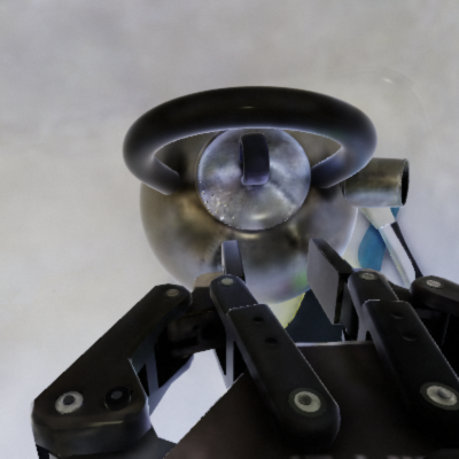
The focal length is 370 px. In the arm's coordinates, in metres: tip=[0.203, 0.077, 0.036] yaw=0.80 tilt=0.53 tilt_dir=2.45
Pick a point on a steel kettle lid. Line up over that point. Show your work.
Steel kettle lid: at (238, 165)
Going straight down, the gripper lands at: (255, 272)
Gap right in the picture ≈ -0.010 m
Gap up in the picture ≈ 0.068 m
Picture right, in the arm's axes = (cos(yaw), sin(yaw)) = (cos(0.80), sin(0.80)) = (0.697, 0.717)
Picture up, in the arm's axes = (-sin(yaw), cos(yaw)) = (-0.717, 0.697)
Move = gap right × picture right + gap up × picture up = -0.010 × (0.697, 0.717) + 0.068 × (-0.717, 0.697) = (-0.056, 0.040) m
New position = tip + move = (0.203, 0.077) + (-0.056, 0.040) = (0.147, 0.117) m
Distance to move = √((-0.056)² + 0.040²) = 0.069 m
Already lined up (within 0.02 m)? 0.069 ≥ 0.02, so no
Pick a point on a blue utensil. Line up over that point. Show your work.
Blue utensil: at (368, 259)
Going straight down, the gripper lands at: (255, 272)
Gap right in the picture ≈ 0.120 m
Gap up in the picture ≈ 0.015 m
Picture right, in the arm's axes = (cos(yaw), sin(yaw)) = (cos(0.80), sin(0.80)) = (0.697, 0.717)
Picture up, in the arm's axes = (-sin(yaw), cos(yaw)) = (-0.717, 0.697)
Move = gap right × picture right + gap up × picture up = 0.120 × (0.697, 0.717) + 0.015 × (-0.717, 0.697) = (0.073, 0.096) m
New position = tip + move = (0.203, 0.077) + (0.073, 0.096) = (0.276, 0.173) m
Distance to move = √(0.073² + 0.096²) = 0.121 m
Already lined up (within 0.02 m)? 0.121 ≥ 0.02, so no
